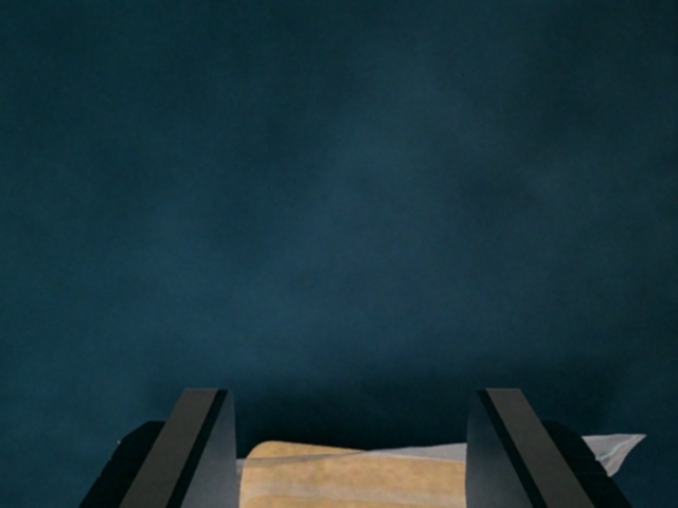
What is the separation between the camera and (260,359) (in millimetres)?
176

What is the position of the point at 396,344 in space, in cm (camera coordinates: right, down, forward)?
(1.4, 2.2, 17.5)

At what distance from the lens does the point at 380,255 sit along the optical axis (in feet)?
0.542

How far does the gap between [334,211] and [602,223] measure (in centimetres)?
6.0

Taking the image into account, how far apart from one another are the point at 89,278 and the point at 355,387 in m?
0.069

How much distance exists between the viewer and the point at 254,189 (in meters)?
0.159

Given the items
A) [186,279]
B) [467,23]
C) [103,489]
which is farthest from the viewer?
[186,279]

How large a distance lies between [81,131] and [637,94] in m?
0.117

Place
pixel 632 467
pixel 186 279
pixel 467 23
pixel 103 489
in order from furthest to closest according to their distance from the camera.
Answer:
pixel 632 467 → pixel 186 279 → pixel 467 23 → pixel 103 489

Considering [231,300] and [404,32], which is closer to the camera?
[404,32]

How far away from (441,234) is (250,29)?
0.198 feet

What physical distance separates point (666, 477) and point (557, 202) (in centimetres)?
8.5

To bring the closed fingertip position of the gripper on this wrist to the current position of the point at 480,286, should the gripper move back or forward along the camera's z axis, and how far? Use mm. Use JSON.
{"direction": "forward", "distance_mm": 61}

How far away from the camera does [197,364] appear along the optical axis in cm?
17.7

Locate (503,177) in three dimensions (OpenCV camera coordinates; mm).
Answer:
(36, -17, 158)

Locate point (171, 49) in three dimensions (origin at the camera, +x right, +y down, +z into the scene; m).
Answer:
(-0.034, -0.042, 0.147)

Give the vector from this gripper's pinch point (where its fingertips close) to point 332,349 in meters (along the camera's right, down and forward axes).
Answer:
(-0.004, -0.008, 0.068)

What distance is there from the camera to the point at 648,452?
187mm

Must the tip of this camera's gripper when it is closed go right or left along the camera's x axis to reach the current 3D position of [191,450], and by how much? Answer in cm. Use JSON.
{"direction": "left", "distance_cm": 2.0}

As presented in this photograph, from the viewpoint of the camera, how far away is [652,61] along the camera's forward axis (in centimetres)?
14.8

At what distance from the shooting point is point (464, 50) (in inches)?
5.79

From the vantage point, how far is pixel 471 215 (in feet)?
0.529

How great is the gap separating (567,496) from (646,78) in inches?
3.99

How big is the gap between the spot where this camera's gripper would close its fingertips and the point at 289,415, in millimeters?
77

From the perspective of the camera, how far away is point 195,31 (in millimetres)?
146

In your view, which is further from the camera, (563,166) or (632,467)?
(632,467)

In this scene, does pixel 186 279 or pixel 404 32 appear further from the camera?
pixel 186 279
